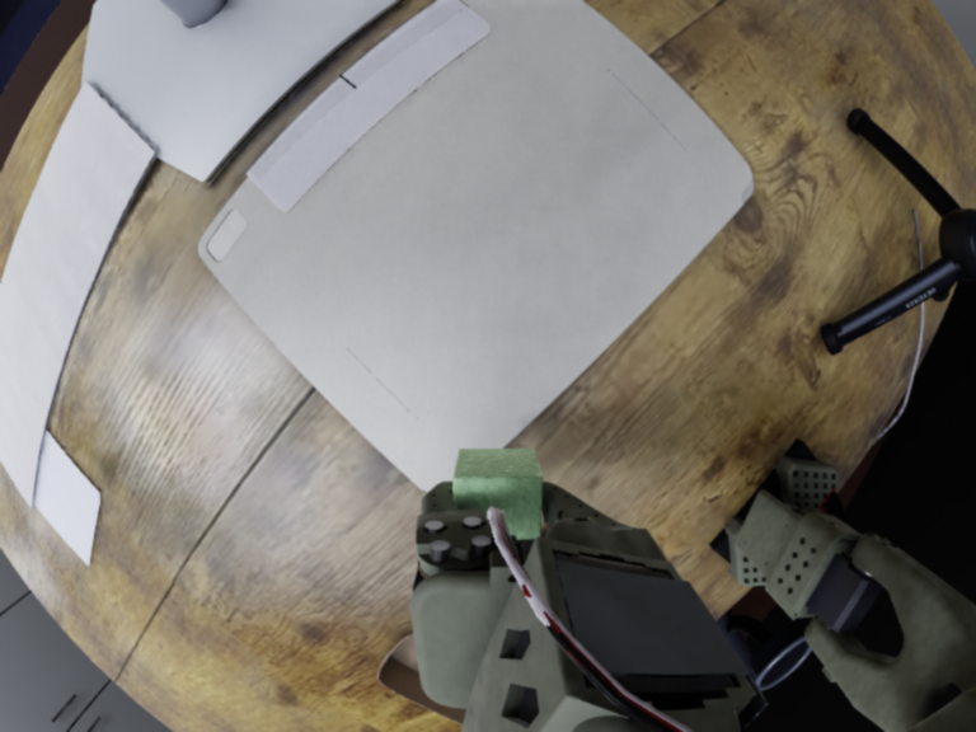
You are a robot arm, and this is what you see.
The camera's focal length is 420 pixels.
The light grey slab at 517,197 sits 209 mm from the camera.
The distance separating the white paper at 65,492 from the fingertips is 410 mm.
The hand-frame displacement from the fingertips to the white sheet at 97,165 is 299 mm left, 199 mm up and 46 mm forward.
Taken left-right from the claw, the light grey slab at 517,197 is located 11 mm right.
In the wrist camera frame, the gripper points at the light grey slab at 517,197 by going up.
